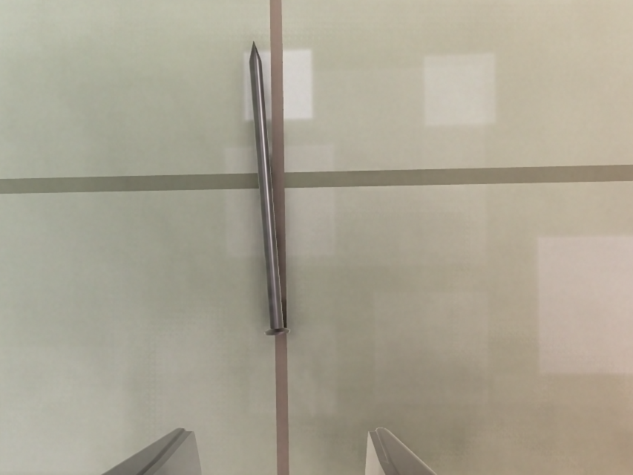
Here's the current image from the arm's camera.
Measured from the camera, the silver nail at pixel column 258, row 105 is 6.9 inches away.
The point at column 288, row 379 appears at a camera distance of 7.0 inches.
The real-world distance between the silver nail at pixel column 258, row 105 and the point at column 76, row 171 is approximately 2.1 inches.
From the lens, the point at column 313, row 52 is about 7.0 inches away.
The actual distance between the point at column 313, row 52 and the point at column 378, row 41 is close to 0.7 inches.
The straight-line distance between the point at column 26, row 0 and the point at column 550, row 165 is 5.6 inches.
The range from the camera to the point at column 378, row 41 is 6.9 inches.
Relative to the camera, the point at column 550, row 165 sits at a depth of 6.7 inches.
